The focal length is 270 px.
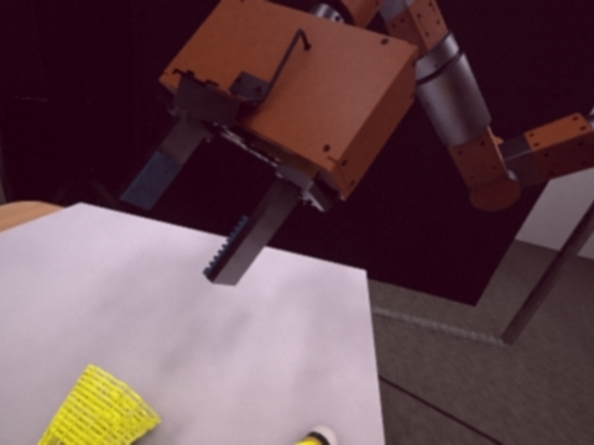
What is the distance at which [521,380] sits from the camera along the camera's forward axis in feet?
3.45

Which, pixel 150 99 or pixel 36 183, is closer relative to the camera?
pixel 150 99

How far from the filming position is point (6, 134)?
129.8cm

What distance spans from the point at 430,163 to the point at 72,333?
4.374ft

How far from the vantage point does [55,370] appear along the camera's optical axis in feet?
0.83

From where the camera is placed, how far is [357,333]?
0.34 m

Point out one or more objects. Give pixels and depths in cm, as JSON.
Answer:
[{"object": "yellow shuttlecock", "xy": [71, 435], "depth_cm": 17.8}]

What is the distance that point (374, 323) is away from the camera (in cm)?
122.4

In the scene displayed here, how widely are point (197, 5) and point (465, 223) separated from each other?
1.58 metres

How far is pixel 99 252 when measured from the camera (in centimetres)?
39.6

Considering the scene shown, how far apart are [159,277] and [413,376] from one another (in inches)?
40.79

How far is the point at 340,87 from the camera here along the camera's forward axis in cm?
15.1

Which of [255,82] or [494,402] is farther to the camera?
[494,402]

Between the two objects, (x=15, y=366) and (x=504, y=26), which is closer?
(x=15, y=366)

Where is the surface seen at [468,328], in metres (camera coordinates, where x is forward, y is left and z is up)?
(1.295, -0.897, -0.548)

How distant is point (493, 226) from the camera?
50.53 inches

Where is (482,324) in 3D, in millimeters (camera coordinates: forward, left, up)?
(1338, -1007, -551)

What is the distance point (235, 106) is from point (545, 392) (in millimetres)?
1584
